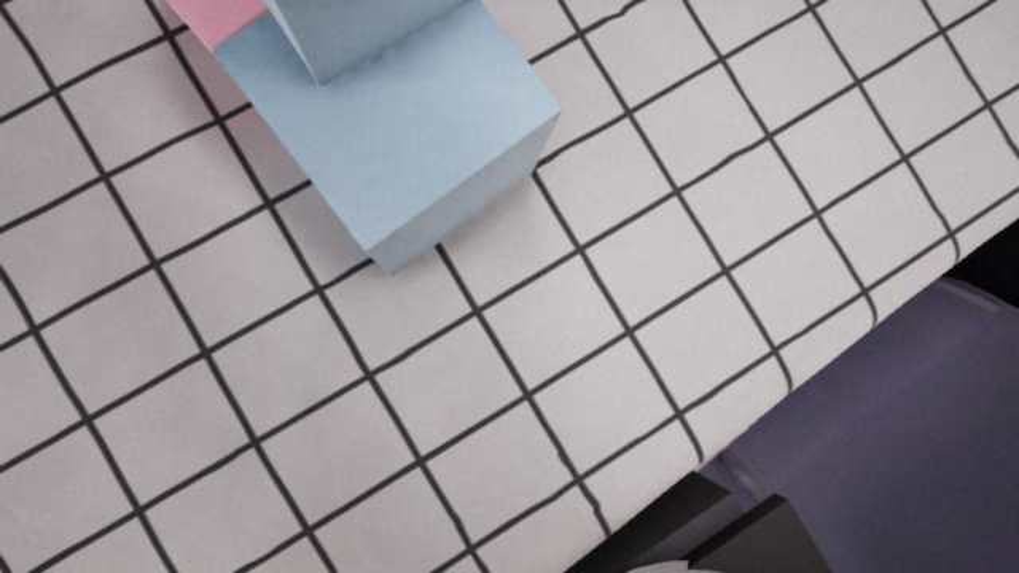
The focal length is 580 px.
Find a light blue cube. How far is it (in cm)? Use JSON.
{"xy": [462, 94], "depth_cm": 16.4}
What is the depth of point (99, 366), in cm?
21.4
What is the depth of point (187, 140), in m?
0.22
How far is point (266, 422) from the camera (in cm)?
21.7
